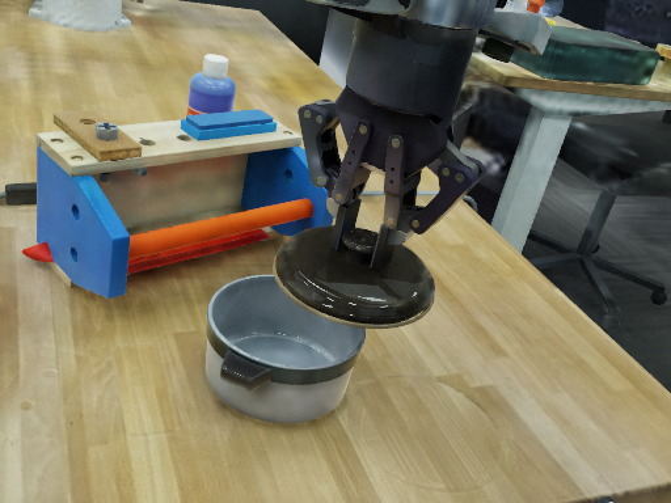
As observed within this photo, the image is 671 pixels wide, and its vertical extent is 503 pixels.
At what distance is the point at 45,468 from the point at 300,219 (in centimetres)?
36.5

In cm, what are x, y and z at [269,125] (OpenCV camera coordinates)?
(-6.7, -12.9, 72.9)

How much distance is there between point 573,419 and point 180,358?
34.1cm

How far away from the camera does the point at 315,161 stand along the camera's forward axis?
0.51m

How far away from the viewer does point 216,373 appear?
54.4 cm

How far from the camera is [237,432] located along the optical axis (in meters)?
0.53

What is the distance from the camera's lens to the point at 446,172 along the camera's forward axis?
45.8cm

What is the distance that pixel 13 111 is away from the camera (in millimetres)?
952

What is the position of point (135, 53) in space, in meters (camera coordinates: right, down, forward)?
(-0.359, -0.357, 1.287)

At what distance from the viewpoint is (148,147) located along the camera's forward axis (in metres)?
0.64

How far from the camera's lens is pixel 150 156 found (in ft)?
2.06

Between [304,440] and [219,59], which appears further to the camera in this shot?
[219,59]

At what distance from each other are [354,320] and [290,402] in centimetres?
8.8

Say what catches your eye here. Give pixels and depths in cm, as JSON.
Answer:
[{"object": "brown wooden strip", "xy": [68, 122], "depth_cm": 63.0}, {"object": "black pot lid", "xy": [367, 305], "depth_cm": 49.1}, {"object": "blue rectangular block", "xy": [220, 130], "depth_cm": 68.9}]

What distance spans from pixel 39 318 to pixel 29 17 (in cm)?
95.8

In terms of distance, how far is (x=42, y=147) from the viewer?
2.016ft

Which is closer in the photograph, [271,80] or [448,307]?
[448,307]

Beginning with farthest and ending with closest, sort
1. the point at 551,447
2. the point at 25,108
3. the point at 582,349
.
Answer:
the point at 25,108 → the point at 582,349 → the point at 551,447
